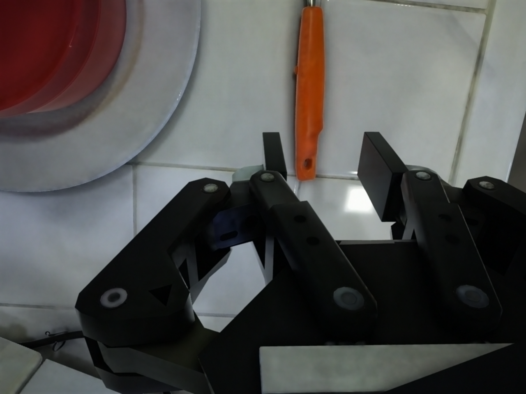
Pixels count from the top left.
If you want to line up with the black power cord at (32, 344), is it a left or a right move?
left
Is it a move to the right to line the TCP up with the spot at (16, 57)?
no
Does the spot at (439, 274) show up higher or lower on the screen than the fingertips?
lower
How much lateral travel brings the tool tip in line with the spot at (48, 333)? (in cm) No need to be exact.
17 centimetres to the left
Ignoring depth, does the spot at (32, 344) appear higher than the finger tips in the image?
no
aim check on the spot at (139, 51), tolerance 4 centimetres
no
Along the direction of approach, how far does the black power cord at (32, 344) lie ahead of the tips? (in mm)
30 millimetres
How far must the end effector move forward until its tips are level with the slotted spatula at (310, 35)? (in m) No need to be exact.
0.08 metres
